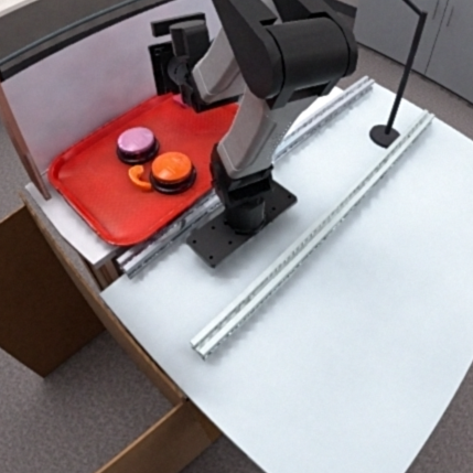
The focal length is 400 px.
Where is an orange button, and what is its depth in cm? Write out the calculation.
Pixel: (169, 174)
Edges: (150, 173), (197, 173)
Apparent size = 197 - 150 = 47 px
Real size ≈ 8.5 cm
Distance = focal length · real size / apparent size = 400 · 8.5 / 47 = 72.3 cm
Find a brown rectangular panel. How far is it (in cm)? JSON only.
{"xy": [58, 314], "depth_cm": 106.4}
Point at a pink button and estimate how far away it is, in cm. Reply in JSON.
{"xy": [130, 153], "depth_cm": 72.1}
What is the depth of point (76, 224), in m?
0.66
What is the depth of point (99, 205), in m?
0.68
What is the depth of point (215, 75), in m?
0.46
